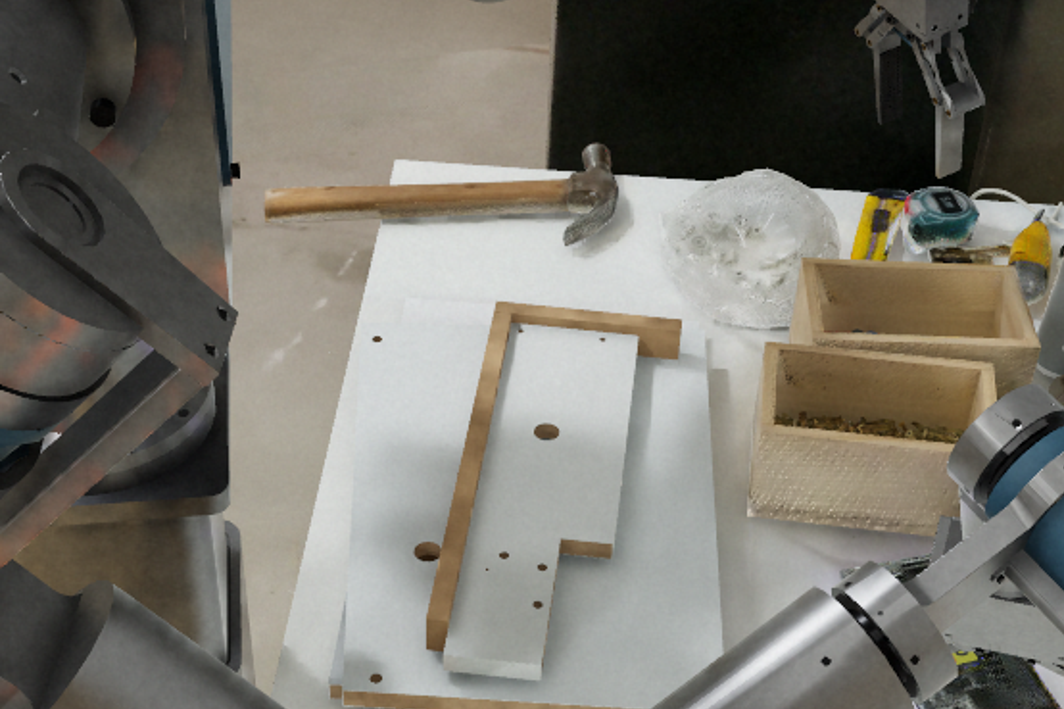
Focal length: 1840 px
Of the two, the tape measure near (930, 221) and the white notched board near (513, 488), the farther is the tape measure.
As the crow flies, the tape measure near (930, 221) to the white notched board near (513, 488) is 0.5 metres.
